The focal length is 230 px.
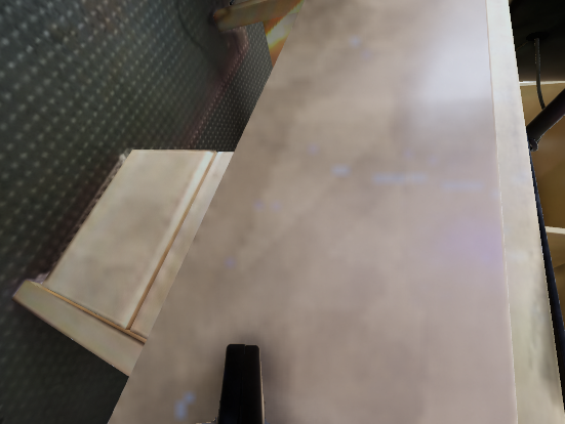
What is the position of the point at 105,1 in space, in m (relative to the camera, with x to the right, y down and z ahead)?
(-0.460, -0.521, 0.565)

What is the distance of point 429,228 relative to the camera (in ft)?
0.354

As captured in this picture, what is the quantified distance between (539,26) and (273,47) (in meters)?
0.768

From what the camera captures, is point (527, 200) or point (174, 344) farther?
point (527, 200)

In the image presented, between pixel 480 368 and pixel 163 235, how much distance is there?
44.8 centimetres

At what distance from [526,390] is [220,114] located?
3.854 feet

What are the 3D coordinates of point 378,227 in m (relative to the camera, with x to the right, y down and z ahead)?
(0.040, 0.009, 0.112)

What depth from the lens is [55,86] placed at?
468mm

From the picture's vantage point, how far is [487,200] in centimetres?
11.1

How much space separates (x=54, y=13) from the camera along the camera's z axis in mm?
465

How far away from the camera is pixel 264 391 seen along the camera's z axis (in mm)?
82

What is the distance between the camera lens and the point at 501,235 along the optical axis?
0.102 metres

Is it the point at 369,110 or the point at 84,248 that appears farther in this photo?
the point at 84,248

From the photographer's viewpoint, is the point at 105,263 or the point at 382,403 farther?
the point at 105,263

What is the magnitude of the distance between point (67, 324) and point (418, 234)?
1.802 ft

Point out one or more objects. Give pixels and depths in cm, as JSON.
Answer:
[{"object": "pale beige box", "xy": [112, 254], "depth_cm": 40.7}]

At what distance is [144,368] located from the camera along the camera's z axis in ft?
0.300

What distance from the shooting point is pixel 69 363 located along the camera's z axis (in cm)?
50.2
